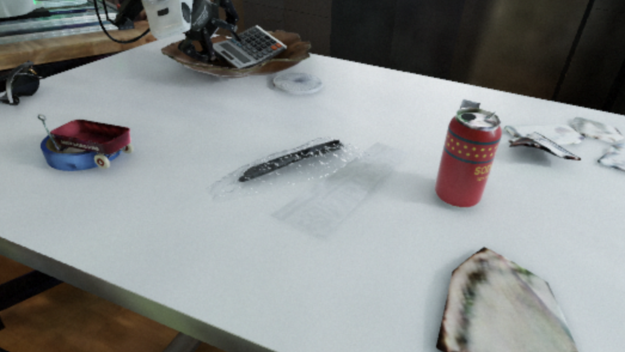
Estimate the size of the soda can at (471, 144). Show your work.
Real span ≈ 13.1 cm
Edges: (456, 206), (480, 109)
Apparent span = √((480 − 456)² + (206 − 109)²) = 100 px
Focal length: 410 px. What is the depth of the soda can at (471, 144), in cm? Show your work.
Depth = focal length × real span ÷ apparent span = 410 × 13.1 ÷ 100 = 53.7 cm
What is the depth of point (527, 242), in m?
0.50
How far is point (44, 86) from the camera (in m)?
0.76
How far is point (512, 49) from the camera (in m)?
2.29
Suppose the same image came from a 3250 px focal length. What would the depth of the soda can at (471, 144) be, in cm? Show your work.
Depth = focal length × real span ÷ apparent span = 3250 × 13.1 ÷ 100 = 425.8 cm
